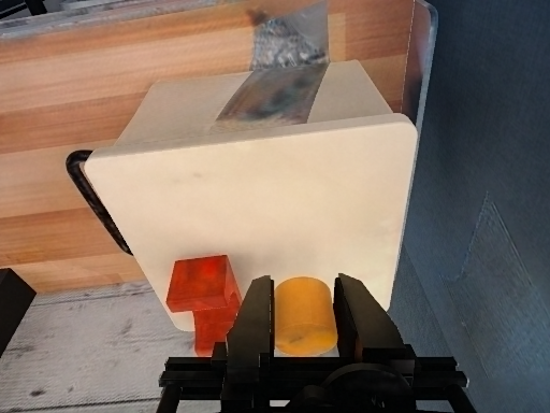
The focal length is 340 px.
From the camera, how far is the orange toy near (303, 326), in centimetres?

13.6 centimetres

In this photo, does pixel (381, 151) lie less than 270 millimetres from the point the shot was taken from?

Yes

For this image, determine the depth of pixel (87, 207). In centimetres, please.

30.2 centimetres

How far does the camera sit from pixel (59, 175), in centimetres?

28.0 centimetres

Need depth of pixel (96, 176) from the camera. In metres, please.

0.157 metres

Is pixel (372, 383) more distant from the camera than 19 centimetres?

No

